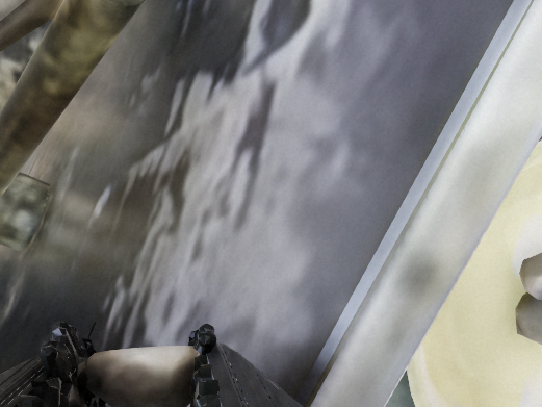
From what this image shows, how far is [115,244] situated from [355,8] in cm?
10.2

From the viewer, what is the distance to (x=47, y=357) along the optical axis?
0.224 feet

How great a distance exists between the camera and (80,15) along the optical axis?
191 millimetres

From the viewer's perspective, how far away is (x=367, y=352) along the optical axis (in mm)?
94

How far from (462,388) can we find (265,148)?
0.266 ft

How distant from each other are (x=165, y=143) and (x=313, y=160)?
8.1cm

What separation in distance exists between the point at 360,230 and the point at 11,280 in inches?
10.22

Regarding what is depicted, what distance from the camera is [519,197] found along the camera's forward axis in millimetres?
169

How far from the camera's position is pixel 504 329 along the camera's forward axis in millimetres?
177

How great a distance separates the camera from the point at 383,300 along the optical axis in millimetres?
93

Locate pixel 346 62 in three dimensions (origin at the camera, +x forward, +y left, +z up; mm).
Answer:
(123, -12, 22)

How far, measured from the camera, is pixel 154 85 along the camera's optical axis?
22.4 cm

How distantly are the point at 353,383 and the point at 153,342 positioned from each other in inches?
2.55

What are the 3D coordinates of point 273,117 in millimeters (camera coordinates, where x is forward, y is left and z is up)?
(139, 0, 16)

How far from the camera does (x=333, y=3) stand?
136mm

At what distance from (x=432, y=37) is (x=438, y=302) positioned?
0.118 ft

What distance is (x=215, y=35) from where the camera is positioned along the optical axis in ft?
0.617

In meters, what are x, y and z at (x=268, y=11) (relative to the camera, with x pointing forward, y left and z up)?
(0.162, 0.001, 0.040)
